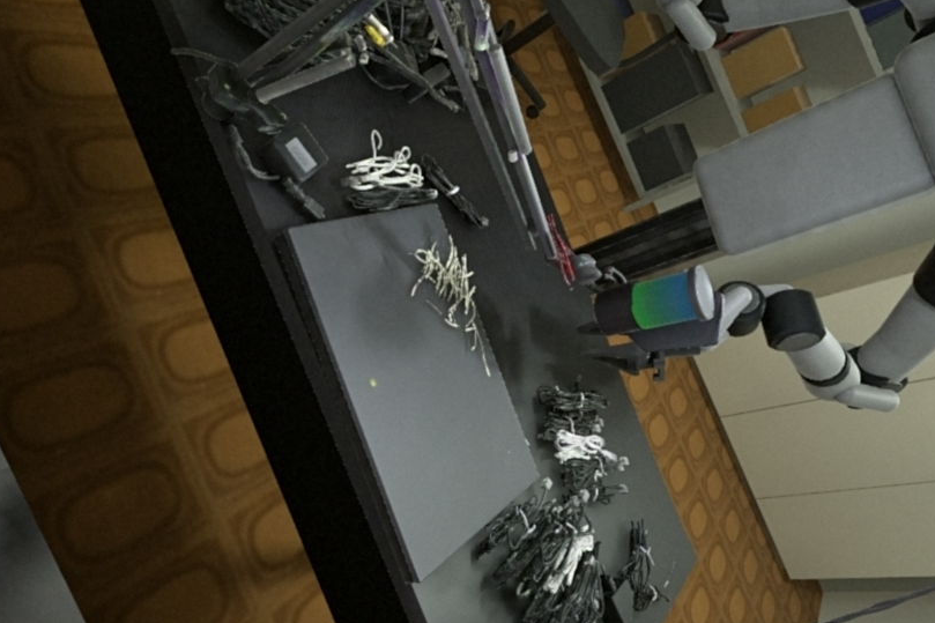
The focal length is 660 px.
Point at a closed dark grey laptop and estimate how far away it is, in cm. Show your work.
Position in the image: (417, 395)
Edge pixels: (354, 217), (473, 534)
Size in the image = √((473 - 354)² + (534 - 217)²) = 339 px
Physical size ≈ 35.8 cm
Depth = focal length × physical size / size in the image = 660 × 35.8 / 339 = 69.7 cm
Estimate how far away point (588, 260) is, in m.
0.660
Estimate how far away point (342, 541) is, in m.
0.743
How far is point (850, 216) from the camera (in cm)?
92.0
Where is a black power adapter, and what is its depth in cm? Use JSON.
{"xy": [287, 156], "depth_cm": 64.7}
